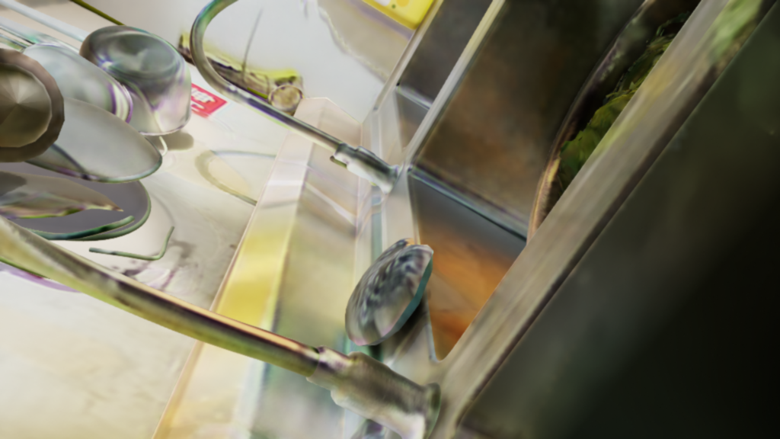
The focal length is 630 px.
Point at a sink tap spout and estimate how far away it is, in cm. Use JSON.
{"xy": [139, 295], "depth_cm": 33.3}
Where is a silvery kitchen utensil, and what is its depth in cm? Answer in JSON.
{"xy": [120, 155], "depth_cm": 54.2}
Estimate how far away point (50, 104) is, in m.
0.131
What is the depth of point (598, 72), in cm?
69.2
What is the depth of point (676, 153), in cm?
28.8
